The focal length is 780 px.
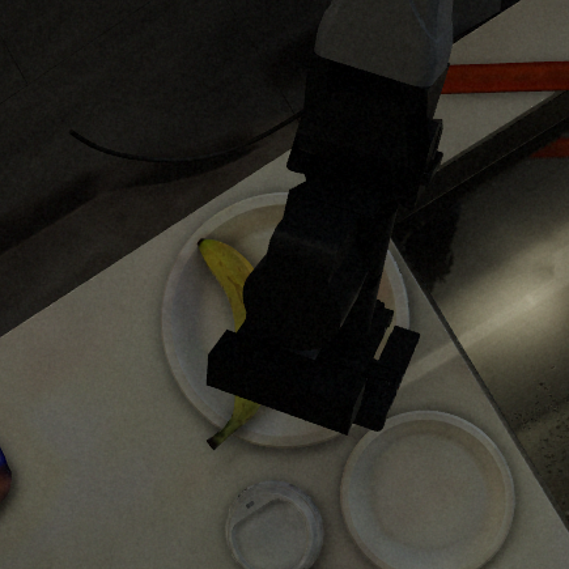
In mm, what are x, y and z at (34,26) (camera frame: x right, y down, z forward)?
(-534, -554, 1769)

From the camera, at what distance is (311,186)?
1.453ft

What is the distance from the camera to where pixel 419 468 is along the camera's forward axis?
690 mm

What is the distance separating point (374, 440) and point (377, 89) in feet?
1.196

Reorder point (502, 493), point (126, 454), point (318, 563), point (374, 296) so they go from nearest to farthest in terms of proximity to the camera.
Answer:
point (374, 296) < point (502, 493) < point (318, 563) < point (126, 454)

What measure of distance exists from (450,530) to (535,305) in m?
0.278

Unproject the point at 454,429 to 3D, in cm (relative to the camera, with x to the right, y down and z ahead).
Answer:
(14.9, 12.8, 67.4)

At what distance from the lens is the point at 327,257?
39.9 centimetres

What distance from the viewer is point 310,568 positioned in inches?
28.04

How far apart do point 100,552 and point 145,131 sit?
1.108 m

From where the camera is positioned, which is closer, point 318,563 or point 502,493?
point 502,493

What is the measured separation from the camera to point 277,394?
0.456 meters

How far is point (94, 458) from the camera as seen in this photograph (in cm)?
76.6

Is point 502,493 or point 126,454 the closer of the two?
point 502,493

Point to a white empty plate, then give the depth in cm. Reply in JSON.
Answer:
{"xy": [442, 472], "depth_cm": 68.5}

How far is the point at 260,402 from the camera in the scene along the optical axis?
1.526 feet

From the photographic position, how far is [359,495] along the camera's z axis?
696 millimetres

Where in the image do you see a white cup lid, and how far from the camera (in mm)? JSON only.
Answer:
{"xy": [266, 529], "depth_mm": 711}

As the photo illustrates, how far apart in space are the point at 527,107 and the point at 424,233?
218 mm
